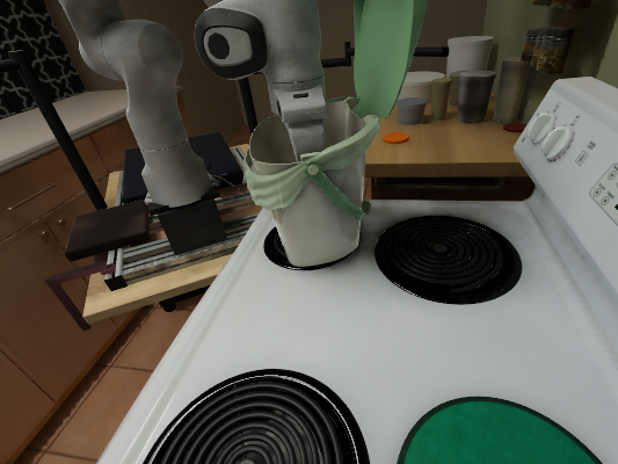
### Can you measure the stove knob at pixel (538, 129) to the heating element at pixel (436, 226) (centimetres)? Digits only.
23.6

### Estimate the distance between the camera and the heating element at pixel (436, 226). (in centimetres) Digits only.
64.5

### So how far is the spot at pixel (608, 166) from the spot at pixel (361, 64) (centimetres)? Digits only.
41.8

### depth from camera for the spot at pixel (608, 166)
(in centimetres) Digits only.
38.0

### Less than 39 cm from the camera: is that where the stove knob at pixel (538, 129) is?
No.

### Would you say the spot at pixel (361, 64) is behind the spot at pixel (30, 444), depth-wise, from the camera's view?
No.

